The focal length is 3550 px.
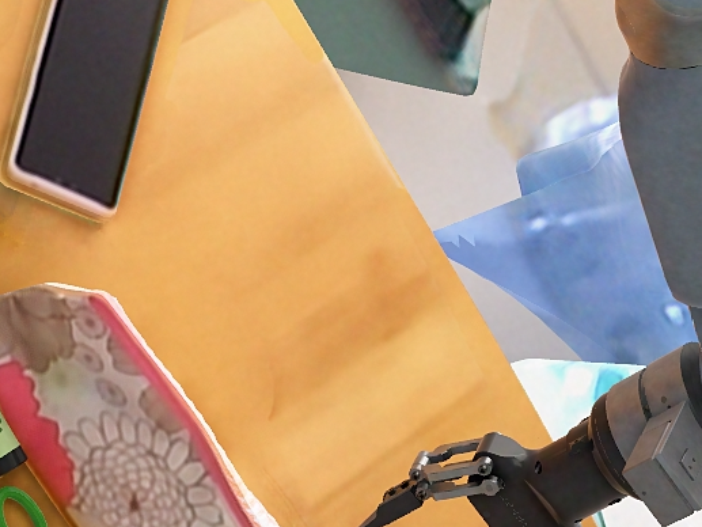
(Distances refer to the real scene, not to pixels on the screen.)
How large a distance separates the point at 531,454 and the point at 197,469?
207 millimetres

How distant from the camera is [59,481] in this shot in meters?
2.085

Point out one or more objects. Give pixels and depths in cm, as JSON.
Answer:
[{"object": "floral pouch", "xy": [188, 501], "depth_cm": 204.9}]

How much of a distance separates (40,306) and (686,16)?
45.2cm

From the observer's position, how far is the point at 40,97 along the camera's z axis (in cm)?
213.5

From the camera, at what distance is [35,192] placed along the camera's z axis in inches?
83.54

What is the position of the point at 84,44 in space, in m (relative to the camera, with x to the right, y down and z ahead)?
(-0.162, -0.133, 2.157)

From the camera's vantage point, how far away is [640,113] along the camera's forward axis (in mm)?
1889

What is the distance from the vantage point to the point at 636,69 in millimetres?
1883

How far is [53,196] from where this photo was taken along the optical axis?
2.126 meters

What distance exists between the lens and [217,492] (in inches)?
80.16

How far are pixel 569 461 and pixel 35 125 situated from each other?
37.7cm

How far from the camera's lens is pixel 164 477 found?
6.725 ft

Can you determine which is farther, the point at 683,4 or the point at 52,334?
the point at 52,334

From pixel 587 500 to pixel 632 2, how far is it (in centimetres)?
38.5

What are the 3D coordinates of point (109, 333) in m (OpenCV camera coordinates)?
(-0.137, 0.040, 2.013)
